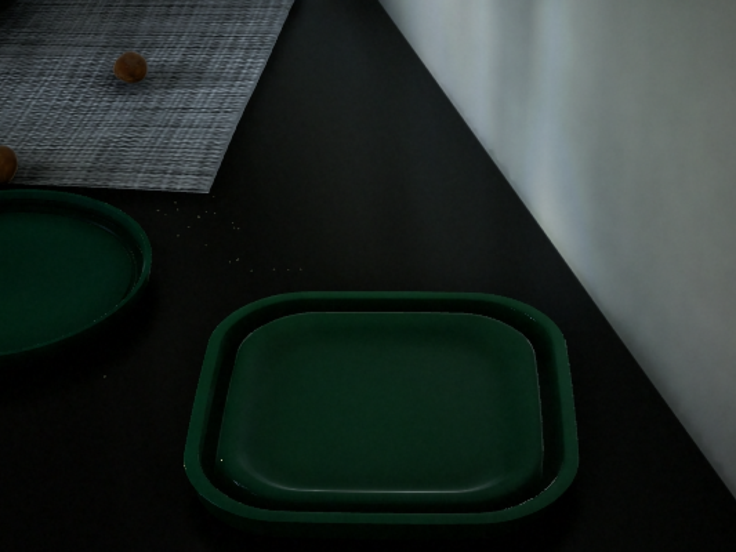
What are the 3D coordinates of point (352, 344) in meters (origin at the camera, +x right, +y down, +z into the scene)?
(-0.004, 0.018, 0.409)

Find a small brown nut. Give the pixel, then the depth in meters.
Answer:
(0, 170), 0.480 meters

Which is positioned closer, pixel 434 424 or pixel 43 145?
pixel 434 424

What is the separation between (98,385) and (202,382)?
0.03 meters

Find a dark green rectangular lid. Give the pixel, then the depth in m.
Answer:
[292,451], 0.372 m

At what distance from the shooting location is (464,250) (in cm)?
45.3

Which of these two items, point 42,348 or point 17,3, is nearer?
point 42,348

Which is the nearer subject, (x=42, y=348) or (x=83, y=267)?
(x=42, y=348)

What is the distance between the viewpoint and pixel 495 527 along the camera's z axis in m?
0.35

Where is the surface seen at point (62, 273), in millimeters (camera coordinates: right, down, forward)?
(-85, -1, 442)

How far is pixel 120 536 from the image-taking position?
353mm

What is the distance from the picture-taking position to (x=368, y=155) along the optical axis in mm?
503

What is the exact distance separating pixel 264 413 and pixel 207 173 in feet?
0.41

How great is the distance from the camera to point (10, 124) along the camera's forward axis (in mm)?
522

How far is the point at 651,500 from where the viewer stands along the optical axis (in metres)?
0.36

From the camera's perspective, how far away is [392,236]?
0.46 metres

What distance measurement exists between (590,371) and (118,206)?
0.16 metres

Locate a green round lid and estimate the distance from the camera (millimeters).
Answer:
(49, 260), 448 millimeters

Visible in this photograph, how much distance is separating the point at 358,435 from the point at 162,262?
0.10 m

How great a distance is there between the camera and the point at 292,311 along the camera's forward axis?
420mm
